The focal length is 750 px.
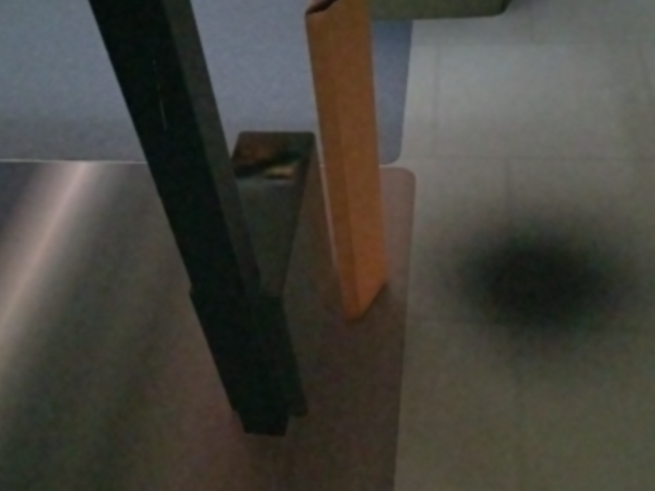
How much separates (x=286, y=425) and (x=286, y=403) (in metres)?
0.033

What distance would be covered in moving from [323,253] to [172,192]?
0.398 metres

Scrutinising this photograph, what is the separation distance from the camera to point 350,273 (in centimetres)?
91.7

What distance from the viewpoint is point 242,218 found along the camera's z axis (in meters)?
0.666

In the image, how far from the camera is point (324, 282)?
98.8cm

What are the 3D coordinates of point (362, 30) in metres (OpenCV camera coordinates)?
(0.034, -0.208, 0.719)

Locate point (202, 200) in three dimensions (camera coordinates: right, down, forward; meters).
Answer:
(-0.100, -0.036, 0.595)

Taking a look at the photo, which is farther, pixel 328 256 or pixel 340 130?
pixel 328 256

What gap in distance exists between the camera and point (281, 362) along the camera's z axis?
0.810 m

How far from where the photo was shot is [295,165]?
0.845m

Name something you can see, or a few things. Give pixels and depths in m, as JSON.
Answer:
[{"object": "tall rectangular block", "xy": [342, 23], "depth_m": 0.681}]

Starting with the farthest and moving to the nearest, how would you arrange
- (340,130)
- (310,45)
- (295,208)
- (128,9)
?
(295,208)
(340,130)
(310,45)
(128,9)

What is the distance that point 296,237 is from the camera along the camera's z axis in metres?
0.791

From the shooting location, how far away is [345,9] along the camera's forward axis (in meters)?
0.677

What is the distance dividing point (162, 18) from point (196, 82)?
0.067 meters

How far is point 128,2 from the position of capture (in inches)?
18.26

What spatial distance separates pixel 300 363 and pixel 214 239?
259 mm

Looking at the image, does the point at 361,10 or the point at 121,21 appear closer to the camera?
the point at 121,21
